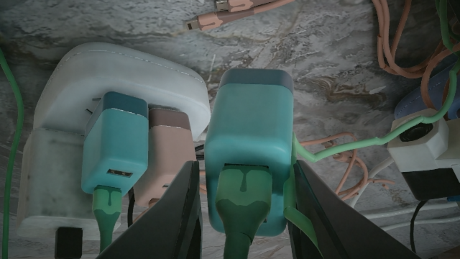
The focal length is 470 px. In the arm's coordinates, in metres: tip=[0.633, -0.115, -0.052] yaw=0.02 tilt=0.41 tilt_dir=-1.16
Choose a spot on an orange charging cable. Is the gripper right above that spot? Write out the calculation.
Orange charging cable: pixel (434, 57)
Going straight down, the gripper lands at: (230, 88)
Error right in the image: about 0.140 m
Error up in the image: about -0.082 m (measured parallel to the ground, though from here the point appears above the landing spot)
Image right, in the arm's axes = (cos(yaw), sin(yaw)) = (cos(0.02), sin(0.02)) = (1.000, 0.020)
Image up, in the arm's axes = (-sin(yaw), cos(yaw)) = (-0.020, 1.000)
Move = error right * image right + error up * image up = 0.140 * (1.000, 0.020) + (-0.082) * (-0.020, 1.000) = (0.142, -0.079) m
Target = tip + move = (0.633, -0.115) + (0.142, -0.079) = (0.775, -0.194) m
Length of the move = sqrt(0.142^2 + (-0.079)^2) = 0.162 m
Lined up (within 0.02 m)? 0.162 >= 0.02, so no
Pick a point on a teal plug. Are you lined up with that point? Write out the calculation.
Teal plug: pixel (123, 142)
Going straight down, the gripper lands at: (230, 88)
Error right in the image: about -0.052 m
Error up in the image: about -0.069 m
Image right, in the arm's axes = (cos(yaw), sin(yaw)) = (cos(0.02), sin(0.02)) = (1.000, 0.020)
Image up, in the arm's axes = (-sin(yaw), cos(yaw)) = (-0.020, 1.000)
Move = error right * image right + error up * image up = -0.052 * (1.000, 0.020) + (-0.069) * (-0.020, 1.000) = (-0.051, -0.070) m
Target = tip + move = (0.633, -0.115) + (-0.051, -0.070) = (0.582, -0.185) m
Length of the move = sqrt((-0.051)^2 + (-0.070)^2) = 0.087 m
Lined up (within 0.02 m)? 0.087 >= 0.02, so no
